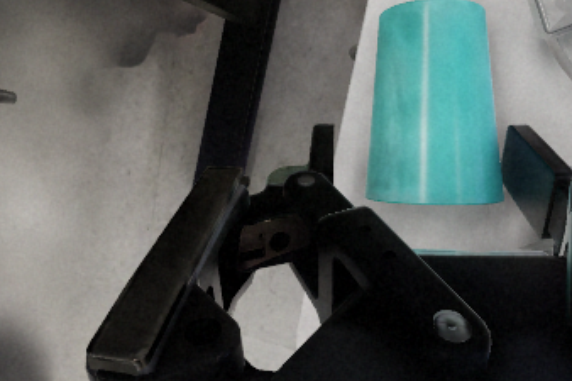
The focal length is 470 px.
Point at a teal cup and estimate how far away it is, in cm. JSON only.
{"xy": [459, 158], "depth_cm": 14.9}
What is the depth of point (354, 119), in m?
0.202
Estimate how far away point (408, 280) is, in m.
0.083
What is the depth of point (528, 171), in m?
0.147
